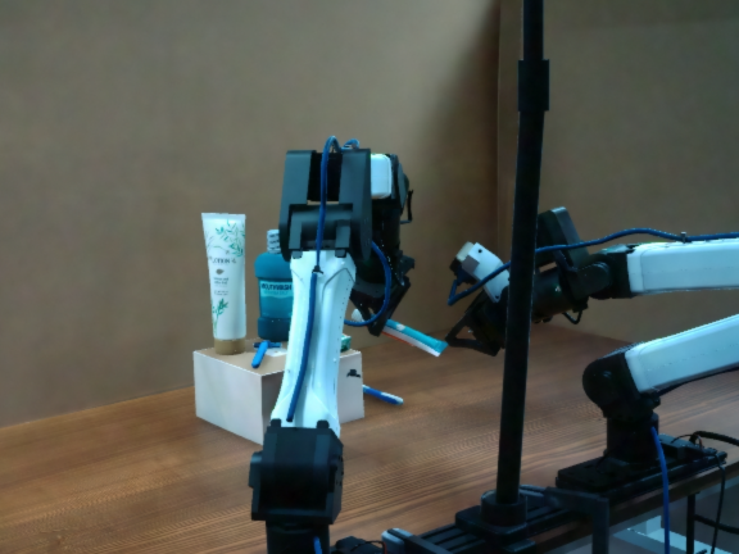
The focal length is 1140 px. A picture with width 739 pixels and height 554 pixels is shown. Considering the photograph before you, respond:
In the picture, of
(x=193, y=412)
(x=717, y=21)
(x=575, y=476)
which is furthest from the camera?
(x=717, y=21)

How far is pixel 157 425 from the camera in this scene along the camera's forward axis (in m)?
1.716

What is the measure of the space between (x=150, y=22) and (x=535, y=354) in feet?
2.884

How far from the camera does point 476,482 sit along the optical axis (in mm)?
1459

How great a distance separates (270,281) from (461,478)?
47.1 cm

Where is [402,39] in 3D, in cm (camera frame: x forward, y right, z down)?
(209.6, 6.0, -43.5)

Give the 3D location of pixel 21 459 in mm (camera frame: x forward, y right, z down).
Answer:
(1581, -486, 255)

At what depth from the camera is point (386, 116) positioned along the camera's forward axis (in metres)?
2.098

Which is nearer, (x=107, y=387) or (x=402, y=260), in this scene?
(x=402, y=260)

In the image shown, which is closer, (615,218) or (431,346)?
(431,346)

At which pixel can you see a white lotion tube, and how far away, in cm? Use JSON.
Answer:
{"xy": [223, 302], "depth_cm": 169.0}

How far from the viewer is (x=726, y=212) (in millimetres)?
1924

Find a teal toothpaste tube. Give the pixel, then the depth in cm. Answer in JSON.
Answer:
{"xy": [406, 334], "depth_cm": 160.7}

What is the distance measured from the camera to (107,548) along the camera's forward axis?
128.8cm

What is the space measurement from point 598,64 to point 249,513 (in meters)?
1.131

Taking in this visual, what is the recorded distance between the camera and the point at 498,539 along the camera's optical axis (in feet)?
4.048

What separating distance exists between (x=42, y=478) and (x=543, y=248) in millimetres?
721

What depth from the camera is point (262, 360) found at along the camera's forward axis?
167.0 centimetres

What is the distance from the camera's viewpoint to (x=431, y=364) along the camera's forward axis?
200.7cm
